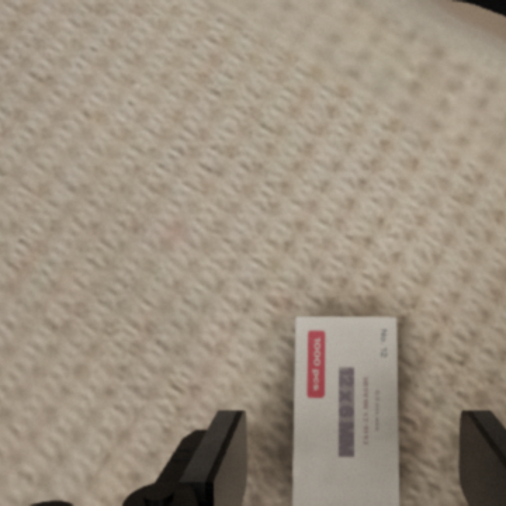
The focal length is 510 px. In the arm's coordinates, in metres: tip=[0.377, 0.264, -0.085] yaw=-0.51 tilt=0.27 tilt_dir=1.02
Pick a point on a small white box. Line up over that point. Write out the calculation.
Small white box: at (367, 440)
Spot straight below the gripper: (350, 440)
Gap right in the image ≈ 0.005 m
Gap up in the image ≈ 0.001 m
Image right, in the arm's axes = (cos(yaw), sin(yaw)) = (cos(-0.51), sin(-0.51)) = (0.873, -0.488)
Image up, in the arm's axes = (-sin(yaw), cos(yaw)) = (0.488, 0.873)
Move = gap right × image right + gap up × image up = 0.005 × (0.873, -0.488) + 0.001 × (0.488, 0.873) = (0.005, -0.002) m
Goal = tip + move = (0.377, 0.264) + (0.005, -0.002) = (0.382, 0.262) m
Length of the move = √(0.005² + (-0.002)²) = 0.005 m
Lined up already (within 0.02 m)? 0.005 < 0.02, so yes
